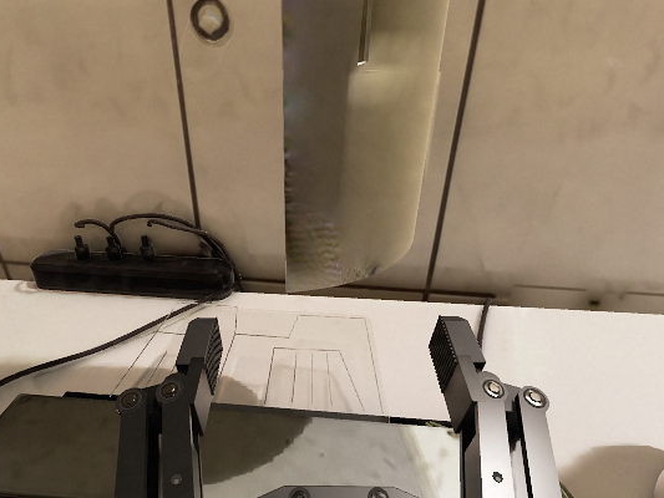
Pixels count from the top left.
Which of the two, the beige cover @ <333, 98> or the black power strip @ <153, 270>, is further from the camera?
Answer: The black power strip.
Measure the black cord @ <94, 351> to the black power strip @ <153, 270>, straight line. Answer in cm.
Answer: Approximately 12.5 centimeters.
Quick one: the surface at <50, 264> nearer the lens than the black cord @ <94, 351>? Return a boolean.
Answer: False
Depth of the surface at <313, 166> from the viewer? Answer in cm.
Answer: Approximately 13.5 centimeters.
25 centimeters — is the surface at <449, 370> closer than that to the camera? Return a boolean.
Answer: True
